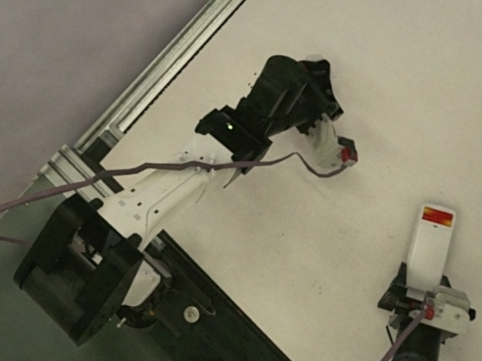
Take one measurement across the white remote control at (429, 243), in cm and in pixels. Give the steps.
True size ~ 13.5 cm
Opposite edges: (419, 290), (439, 205)
Size in the image = sqrt((439 - 419)**2 + (290 - 205)**2) = 87 px
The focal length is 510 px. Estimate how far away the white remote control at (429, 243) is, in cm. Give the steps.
Depth = focal length * true size / size in the image = 510 * 13.5 / 87 = 79.1 cm
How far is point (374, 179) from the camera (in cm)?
85.6
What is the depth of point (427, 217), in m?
0.79
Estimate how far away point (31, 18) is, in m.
0.64
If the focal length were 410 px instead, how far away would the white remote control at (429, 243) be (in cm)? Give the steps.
Depth = focal length * true size / size in the image = 410 * 13.5 / 87 = 63.6 cm
